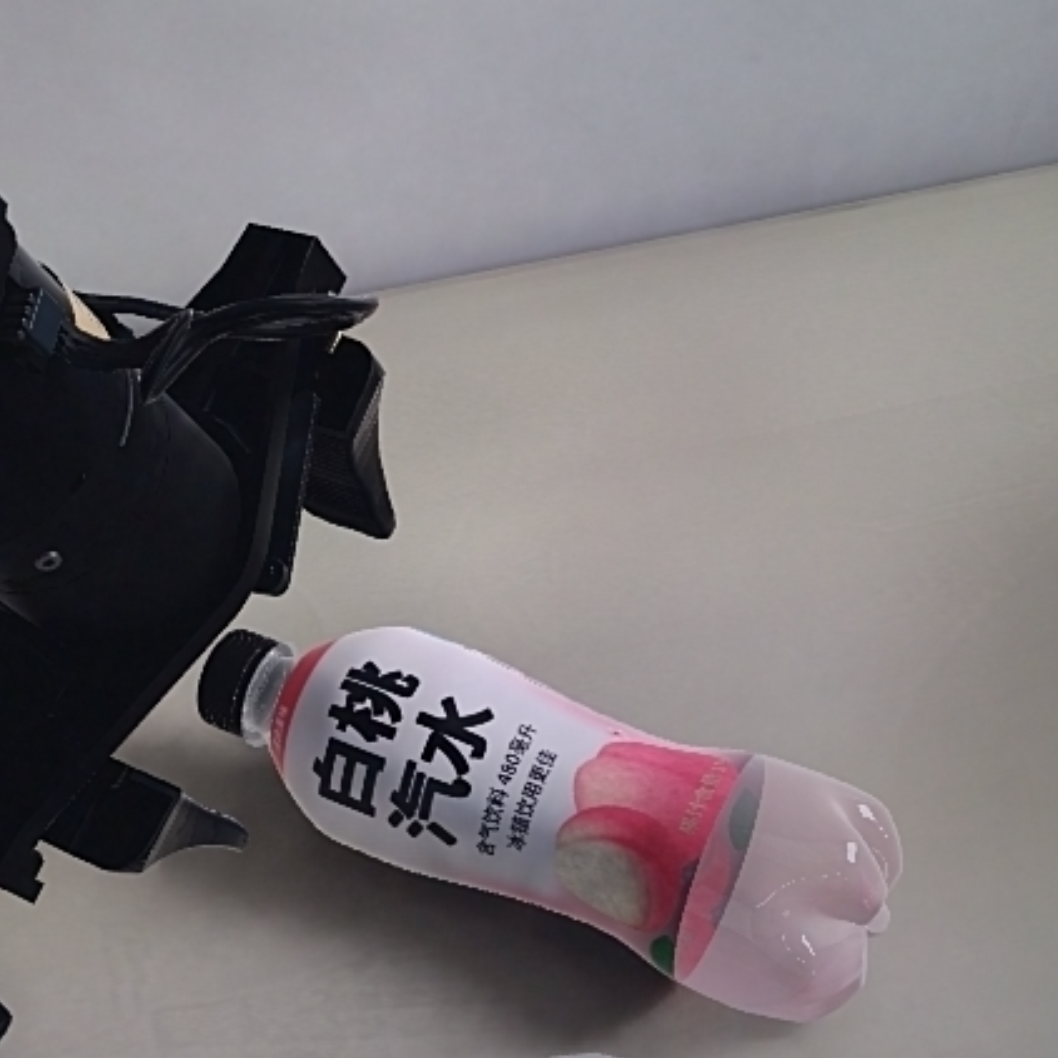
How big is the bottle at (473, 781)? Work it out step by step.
Real size ≈ 19.4 cm
Edges: (234, 697), (887, 929)
Size in the image = √((887 − 234)² + (929 − 697)²) = 693 px
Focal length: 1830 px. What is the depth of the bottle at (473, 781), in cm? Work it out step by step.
Depth = focal length × real size ÷ size in the image = 1830 × 19.4 ÷ 693 = 51.2 cm
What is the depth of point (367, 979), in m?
0.52
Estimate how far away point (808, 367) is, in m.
0.73
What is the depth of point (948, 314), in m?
0.75
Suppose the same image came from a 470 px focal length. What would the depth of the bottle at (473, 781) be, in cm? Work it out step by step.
Depth = focal length × real size ÷ size in the image = 470 × 19.4 ÷ 693 = 13.2 cm
